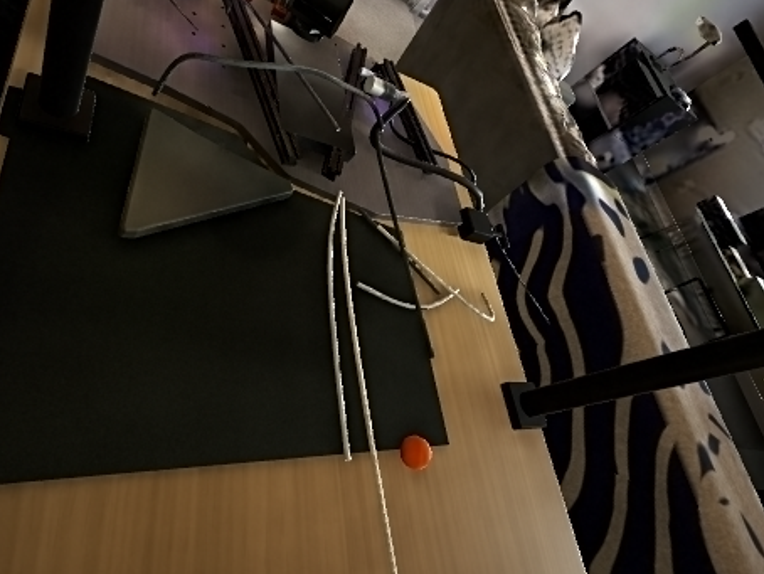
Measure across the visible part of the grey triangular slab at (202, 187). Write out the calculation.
Physical span ≈ 14.2 cm
Endpoints: (133, 171), (264, 203)
Span in pixels = sqrt((264 - 133)^2 + (203 - 171)^2) = 135 px
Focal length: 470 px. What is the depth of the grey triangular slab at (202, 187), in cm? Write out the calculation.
Depth = focal length * physical span / span in pixels = 470 * 14.2 / 135 = 49.4 cm
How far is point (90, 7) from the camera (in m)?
0.351
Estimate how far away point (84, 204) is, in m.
0.428
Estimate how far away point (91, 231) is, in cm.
42.0
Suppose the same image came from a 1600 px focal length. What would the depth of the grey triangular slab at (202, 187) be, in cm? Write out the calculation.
Depth = focal length * physical span / span in pixels = 1600 * 14.2 / 135 = 168.3 cm
